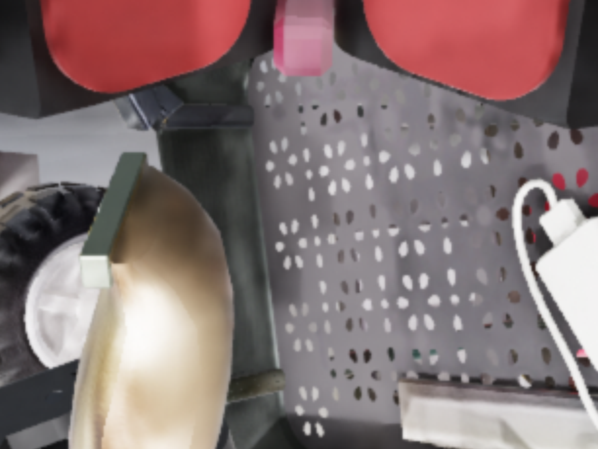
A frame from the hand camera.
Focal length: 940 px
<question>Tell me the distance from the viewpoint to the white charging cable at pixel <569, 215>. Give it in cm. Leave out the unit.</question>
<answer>37.0</answer>
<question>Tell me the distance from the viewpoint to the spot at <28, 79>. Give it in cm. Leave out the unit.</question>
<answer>11.6</answer>
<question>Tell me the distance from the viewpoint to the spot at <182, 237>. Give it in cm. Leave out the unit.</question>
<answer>19.9</answer>
